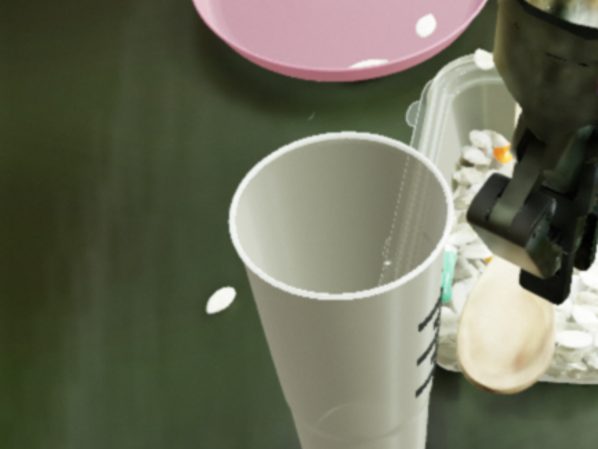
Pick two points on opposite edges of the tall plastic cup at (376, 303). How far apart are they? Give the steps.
True size ~ 8.5 cm
Opposite edges: (266, 340), (444, 281)
Size in pixels = sqrt((444 - 266)**2 + (340 - 281)**2) = 188 px
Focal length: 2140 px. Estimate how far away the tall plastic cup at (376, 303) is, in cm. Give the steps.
Distance = focal length * true size / size in pixels = 2140 * 8.5 / 188 = 96.8 cm
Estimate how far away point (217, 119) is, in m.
1.222
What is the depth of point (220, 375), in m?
1.094
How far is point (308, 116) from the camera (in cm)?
122.1
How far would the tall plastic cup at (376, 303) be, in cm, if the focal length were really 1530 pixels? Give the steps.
Distance = focal length * true size / size in pixels = 1530 * 8.5 / 188 = 69.2 cm
